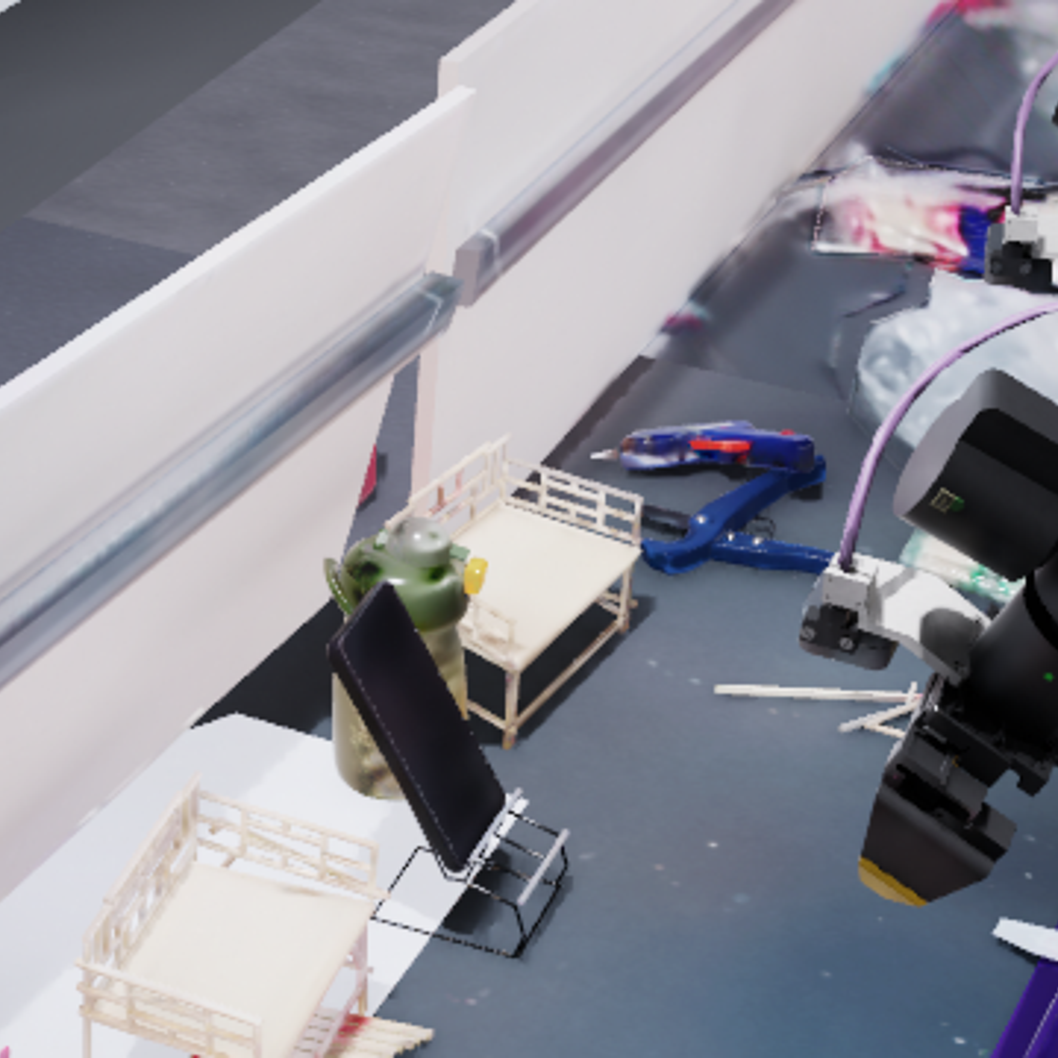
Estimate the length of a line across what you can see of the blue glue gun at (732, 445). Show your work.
Real span ≈ 14.8 cm
Endpoints: (620, 444), (814, 447)
Apparent span = √((814 - 620)² + (447 - 444)²) = 194 px
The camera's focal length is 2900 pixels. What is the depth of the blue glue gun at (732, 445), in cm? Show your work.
Depth = focal length · real span / apparent span = 2900 · 14.8 / 194 = 221.2 cm
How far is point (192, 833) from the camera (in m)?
1.597
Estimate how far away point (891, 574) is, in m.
1.291
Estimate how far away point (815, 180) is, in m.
2.676
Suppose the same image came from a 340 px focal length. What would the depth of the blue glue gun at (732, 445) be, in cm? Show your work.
Depth = focal length · real span / apparent span = 340 · 14.8 / 194 = 25.9 cm
